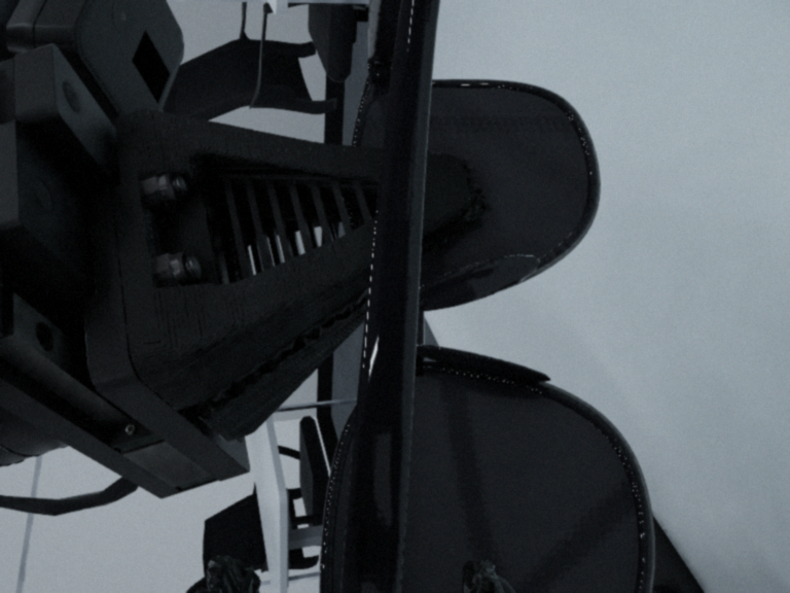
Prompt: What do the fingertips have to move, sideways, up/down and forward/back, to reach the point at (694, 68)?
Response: Move the gripper 13.5 cm to the right, 3.0 cm up and 28.9 cm forward.

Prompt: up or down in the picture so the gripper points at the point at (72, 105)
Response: Nudge it up.

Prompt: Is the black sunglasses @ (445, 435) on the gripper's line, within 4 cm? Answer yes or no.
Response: Yes.

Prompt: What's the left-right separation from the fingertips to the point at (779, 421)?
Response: Roughly 15.7 cm to the right.

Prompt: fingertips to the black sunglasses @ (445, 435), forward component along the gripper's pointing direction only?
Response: Roughly 5.9 cm.

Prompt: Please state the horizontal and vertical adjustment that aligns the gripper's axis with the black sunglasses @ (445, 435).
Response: To center the black sunglasses @ (445, 435) on the tool axis, the gripper moves 1.4 cm to the right and 1.3 cm down.

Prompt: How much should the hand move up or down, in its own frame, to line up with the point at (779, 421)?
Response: The up/down offset of the point at (779, 421) from the tool axis, in the gripper frame, is 9.6 cm down.

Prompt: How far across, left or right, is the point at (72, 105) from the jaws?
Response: Maybe 6.1 cm to the left.

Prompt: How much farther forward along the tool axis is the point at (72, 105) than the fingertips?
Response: 8.9 cm forward.

